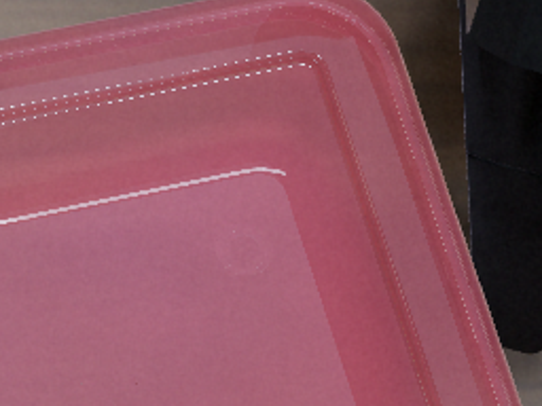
Find the distance between the surface at (504, 53) and the surface at (473, 206). (in cm) A rough figure will do. Reply in plain English. Answer: Estimated: 10 cm.
I need to know: is the surface at (473, 206) nearer the camera than the surface at (504, 53) is? Answer: no
How far does the camera sit from the surface at (526, 381) (cm)? A rough figure will do. Reply in plain English. Answer: About 61 cm.
Estimate depth: the surface at (475, 174). (in cm) A rough figure will do. Reply in plain English. Answer: The depth is 56 cm.
